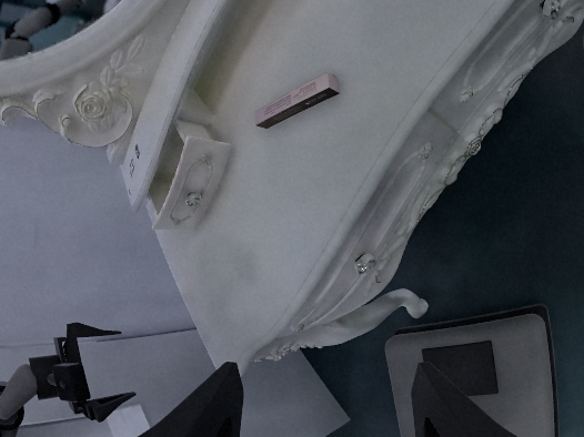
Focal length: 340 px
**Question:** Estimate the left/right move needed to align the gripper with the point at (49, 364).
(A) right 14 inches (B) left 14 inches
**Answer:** (B)

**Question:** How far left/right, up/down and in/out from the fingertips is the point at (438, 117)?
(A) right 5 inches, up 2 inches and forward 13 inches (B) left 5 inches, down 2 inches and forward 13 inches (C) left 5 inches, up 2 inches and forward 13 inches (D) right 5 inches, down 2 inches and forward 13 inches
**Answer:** (A)

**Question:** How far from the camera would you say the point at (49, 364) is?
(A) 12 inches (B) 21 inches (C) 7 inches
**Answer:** (A)

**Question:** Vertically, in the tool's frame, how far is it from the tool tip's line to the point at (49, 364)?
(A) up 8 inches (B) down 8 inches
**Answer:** (B)

